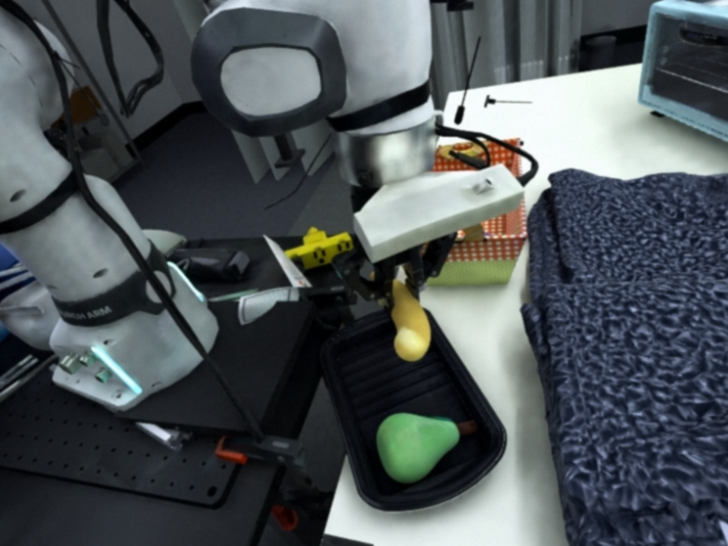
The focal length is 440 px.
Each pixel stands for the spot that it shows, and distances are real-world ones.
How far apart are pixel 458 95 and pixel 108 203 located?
99.1 cm

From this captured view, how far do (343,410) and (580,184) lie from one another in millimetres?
483

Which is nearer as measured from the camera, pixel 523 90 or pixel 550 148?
pixel 550 148

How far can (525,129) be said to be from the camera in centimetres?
94.3

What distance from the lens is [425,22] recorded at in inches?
12.14

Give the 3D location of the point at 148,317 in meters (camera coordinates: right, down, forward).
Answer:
(-0.238, 0.049, 0.488)

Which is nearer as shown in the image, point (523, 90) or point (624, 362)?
point (624, 362)

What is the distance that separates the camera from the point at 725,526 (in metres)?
0.292

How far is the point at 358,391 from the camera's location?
1.748 ft

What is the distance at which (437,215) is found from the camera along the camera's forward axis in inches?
12.95

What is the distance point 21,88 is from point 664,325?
596mm

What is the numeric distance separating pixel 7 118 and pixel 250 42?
8.00 inches

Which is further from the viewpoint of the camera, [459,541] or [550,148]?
[550,148]

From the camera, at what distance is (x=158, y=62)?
1.515 ft

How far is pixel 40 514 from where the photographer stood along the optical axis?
488 mm

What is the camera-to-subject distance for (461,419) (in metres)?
0.474

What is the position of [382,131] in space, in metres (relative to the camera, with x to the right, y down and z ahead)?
(0.014, -0.108, 0.336)
